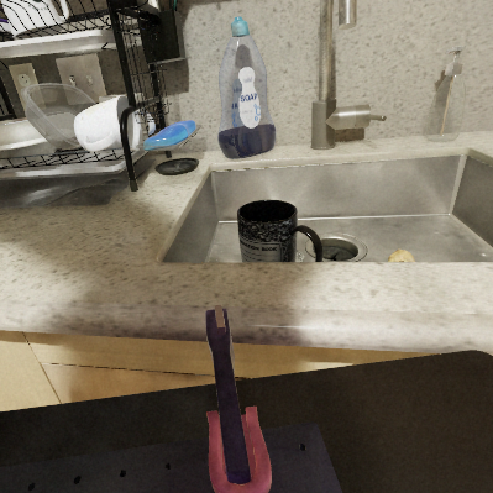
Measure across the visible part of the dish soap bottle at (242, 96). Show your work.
Physical size ~ 10.4 cm
Endpoints: (219, 96), (266, 96)
Size in the image = 266 - 219 = 47 px
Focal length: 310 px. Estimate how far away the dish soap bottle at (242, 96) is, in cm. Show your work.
Distance from the camera = focal length * physical size / size in the image = 310 * 10.4 / 47 = 68.6 cm
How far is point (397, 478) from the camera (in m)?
0.165
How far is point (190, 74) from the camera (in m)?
0.739
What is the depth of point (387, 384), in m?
0.211
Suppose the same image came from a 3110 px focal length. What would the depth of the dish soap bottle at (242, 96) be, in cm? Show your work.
Distance from the camera = focal length * physical size / size in the image = 3110 * 10.4 / 47 = 688.2 cm
